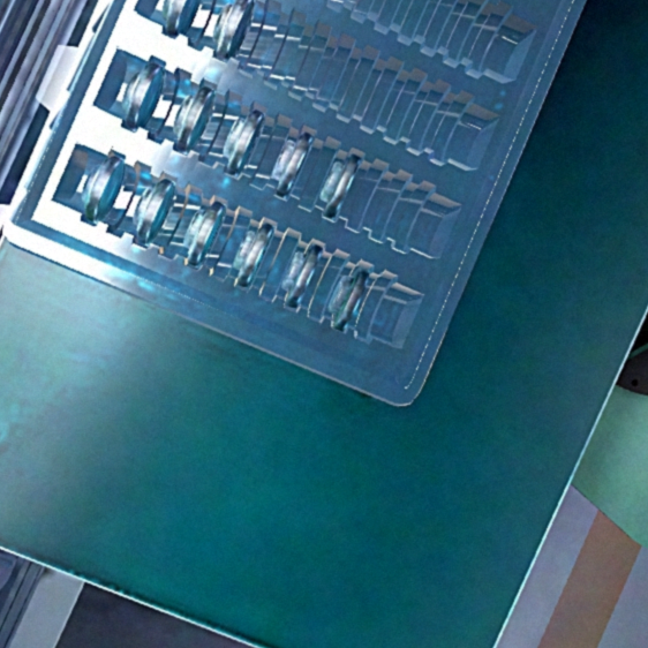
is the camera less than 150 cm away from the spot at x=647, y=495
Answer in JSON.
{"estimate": true}
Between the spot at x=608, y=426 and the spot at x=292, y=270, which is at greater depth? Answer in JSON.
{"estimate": "spot at x=608, y=426"}
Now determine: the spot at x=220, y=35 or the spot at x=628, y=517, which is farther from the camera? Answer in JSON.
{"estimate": "spot at x=628, y=517"}
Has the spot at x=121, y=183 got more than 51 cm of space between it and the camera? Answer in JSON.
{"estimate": false}
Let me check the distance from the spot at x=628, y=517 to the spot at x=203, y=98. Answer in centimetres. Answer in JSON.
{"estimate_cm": 83.1}
